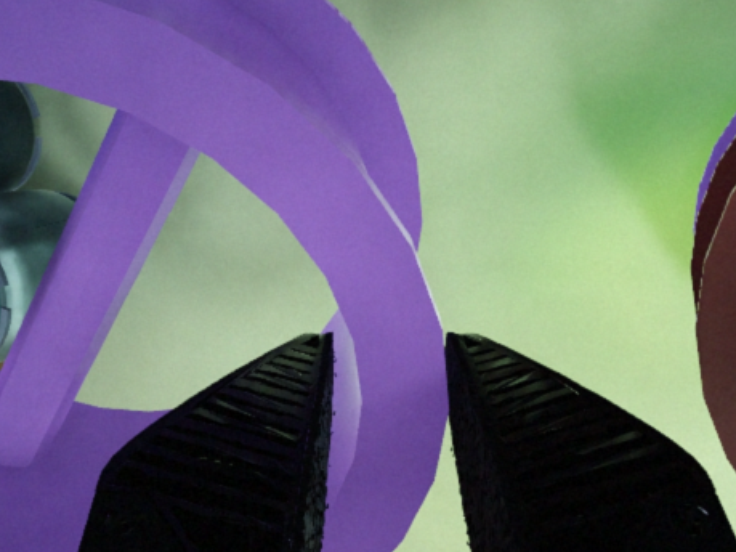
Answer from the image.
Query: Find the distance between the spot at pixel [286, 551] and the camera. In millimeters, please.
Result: 100 millimeters
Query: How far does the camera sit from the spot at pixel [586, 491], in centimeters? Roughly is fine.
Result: 11 centimeters
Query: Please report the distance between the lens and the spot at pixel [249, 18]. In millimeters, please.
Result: 171 millimeters
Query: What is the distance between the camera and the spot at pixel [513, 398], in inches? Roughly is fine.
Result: 5 inches
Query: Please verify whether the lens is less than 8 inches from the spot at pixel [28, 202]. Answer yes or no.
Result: no
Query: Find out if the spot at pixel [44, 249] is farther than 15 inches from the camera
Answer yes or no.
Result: no
